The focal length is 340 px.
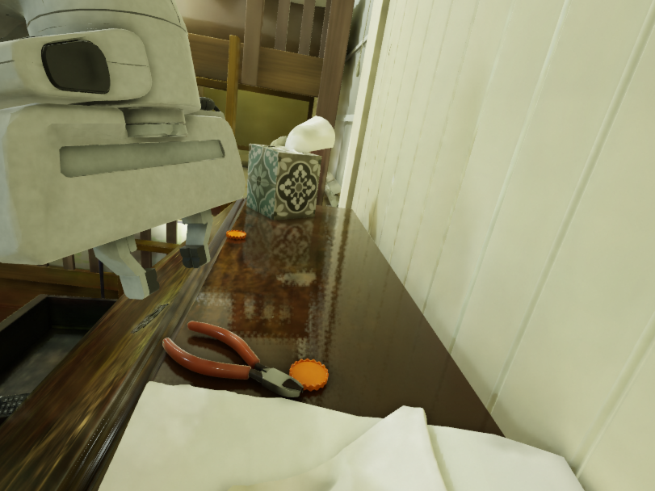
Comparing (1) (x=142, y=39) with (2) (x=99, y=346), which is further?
(2) (x=99, y=346)

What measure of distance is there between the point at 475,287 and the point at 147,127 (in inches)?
12.76

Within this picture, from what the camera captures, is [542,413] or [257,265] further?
[257,265]

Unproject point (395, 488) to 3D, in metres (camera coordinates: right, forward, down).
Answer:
(0.037, 0.186, 0.134)

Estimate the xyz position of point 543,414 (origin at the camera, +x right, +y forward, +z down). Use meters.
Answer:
(0.161, 0.255, 0.126)

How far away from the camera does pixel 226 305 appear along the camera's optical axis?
366 mm

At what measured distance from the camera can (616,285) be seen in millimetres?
213

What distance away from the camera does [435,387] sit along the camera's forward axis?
0.961 ft

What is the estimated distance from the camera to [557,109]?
0.276 metres

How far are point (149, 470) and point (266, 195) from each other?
0.540 meters

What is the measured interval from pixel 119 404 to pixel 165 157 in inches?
6.87

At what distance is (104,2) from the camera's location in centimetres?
18.1

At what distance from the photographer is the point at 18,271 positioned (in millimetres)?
1363

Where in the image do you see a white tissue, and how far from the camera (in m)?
(324,136), 0.726 m

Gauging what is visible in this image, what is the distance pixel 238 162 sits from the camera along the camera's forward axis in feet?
1.055

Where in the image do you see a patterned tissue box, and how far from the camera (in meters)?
[285,178], 0.666 meters

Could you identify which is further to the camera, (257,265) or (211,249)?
(211,249)

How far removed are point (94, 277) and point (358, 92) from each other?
1.252 metres

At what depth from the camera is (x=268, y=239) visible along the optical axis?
1.894ft
